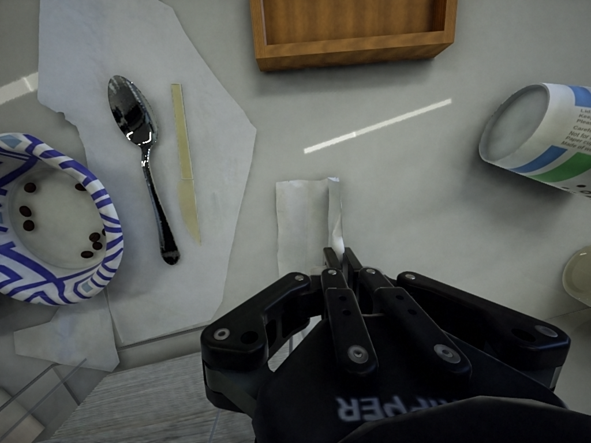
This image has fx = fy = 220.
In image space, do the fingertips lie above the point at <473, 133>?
No

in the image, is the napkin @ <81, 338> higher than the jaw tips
No

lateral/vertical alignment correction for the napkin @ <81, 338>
Left 0.276 meters and down 0.125 meters

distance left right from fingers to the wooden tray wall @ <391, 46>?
Right 0.043 meters

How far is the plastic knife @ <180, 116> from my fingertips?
0.184 meters

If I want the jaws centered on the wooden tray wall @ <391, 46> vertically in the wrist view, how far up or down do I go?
Up 0.155 meters

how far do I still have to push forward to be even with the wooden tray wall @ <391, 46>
0.042 meters

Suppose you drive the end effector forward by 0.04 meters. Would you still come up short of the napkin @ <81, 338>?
Yes

